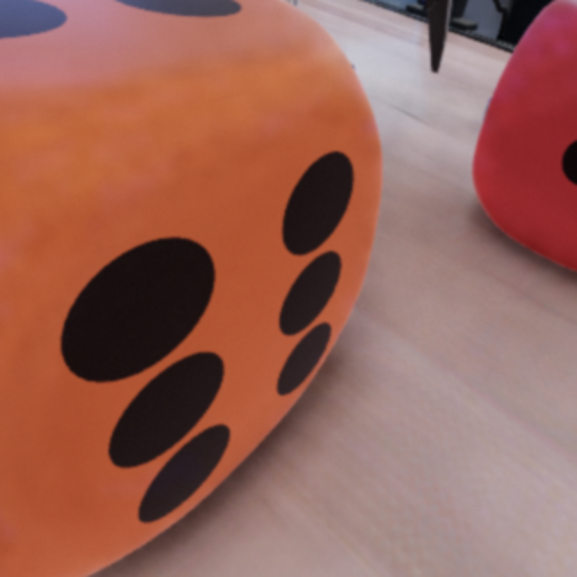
Looking at this photo, what's the depth of the surface at column 349, row 431?
A) 0.155 m
B) 0.105 m
C) 0.336 m
D) 0.228 m
Answer:
B
What's the range from the camera to the surface at column 556, row 196?
A) 0.279 m
B) 0.133 m
C) 0.064 m
D) 0.030 m
Answer:
B
how much deeper in the frame is the surface at column 524, row 113 than the surface at column 576, row 29
Answer:
0.020 m.
How far off is the surface at column 342, row 237 from whoever took this picture?
A) 0.111 m
B) 0.077 m
Answer:
B
Based on this photo, what's the distance between the surface at column 342, row 237 and the surface at column 576, row 29?
A) 0.105 m
B) 0.203 m
C) 0.028 m
D) 0.054 m
Answer:
A
